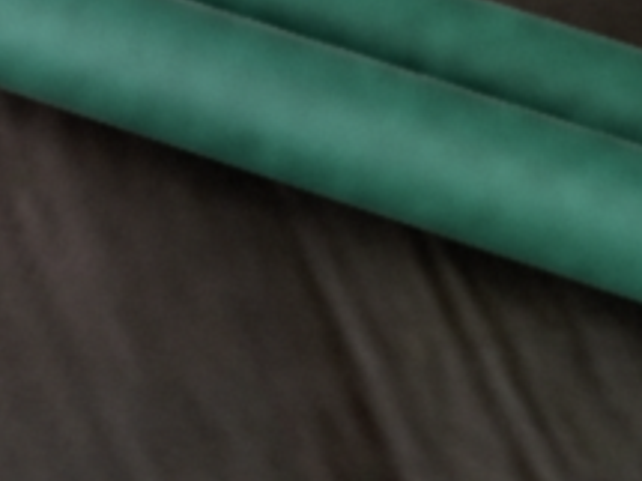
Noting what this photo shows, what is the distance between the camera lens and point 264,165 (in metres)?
0.303

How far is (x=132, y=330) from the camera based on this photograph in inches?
11.23

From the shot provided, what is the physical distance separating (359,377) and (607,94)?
0.054 m

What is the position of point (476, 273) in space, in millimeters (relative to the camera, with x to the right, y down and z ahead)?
(21, 4, 297)

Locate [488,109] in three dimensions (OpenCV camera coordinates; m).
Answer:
(0.022, -0.017, 0.293)

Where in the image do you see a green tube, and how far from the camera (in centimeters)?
[467, 156], 28.9 centimeters

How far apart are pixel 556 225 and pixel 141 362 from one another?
0.184 feet

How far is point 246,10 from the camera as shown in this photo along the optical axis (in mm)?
320

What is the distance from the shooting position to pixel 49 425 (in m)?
0.271

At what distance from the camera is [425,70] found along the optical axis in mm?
310

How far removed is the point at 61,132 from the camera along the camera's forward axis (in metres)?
0.318

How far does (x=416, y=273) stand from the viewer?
29.7 centimetres

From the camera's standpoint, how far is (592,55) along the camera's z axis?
304 millimetres
